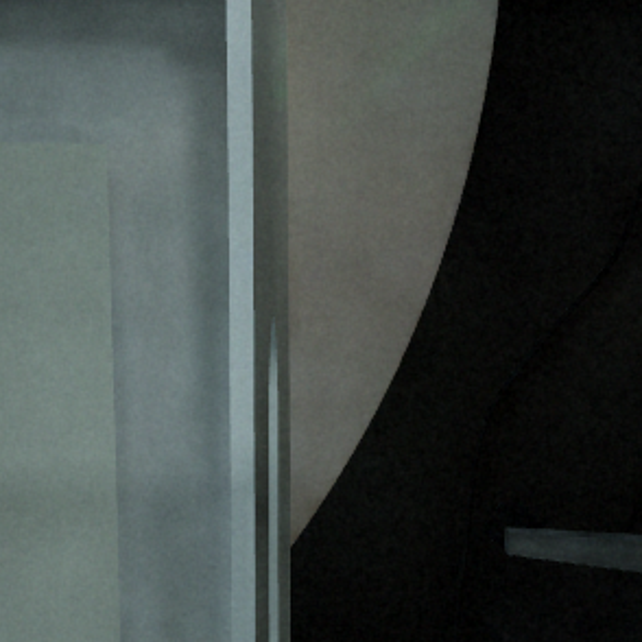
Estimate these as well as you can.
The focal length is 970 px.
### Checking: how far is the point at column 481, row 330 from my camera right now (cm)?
Approximately 122.7 cm.

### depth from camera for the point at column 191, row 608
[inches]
Approximately 10.5 in.

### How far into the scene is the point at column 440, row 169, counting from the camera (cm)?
Approximately 45.8 cm.

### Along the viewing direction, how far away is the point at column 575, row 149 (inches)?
Approximately 47.9 in.

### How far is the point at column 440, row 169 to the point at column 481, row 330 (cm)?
Approximately 78.7 cm.

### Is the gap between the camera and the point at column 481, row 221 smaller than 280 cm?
Yep.

